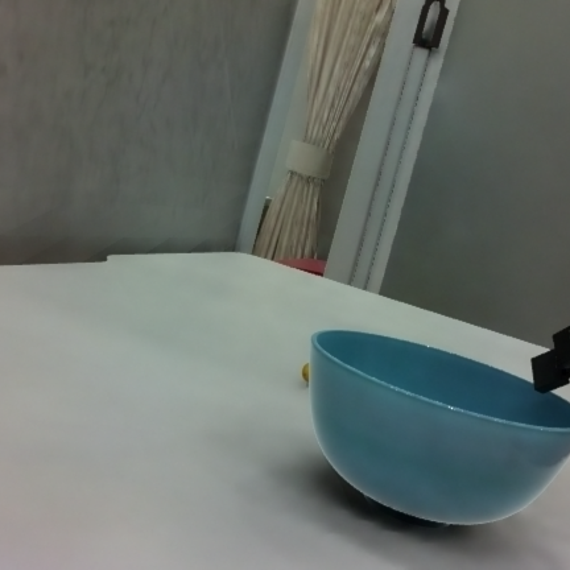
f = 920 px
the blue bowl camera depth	41.2 centimetres
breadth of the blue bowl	12.2 centimetres
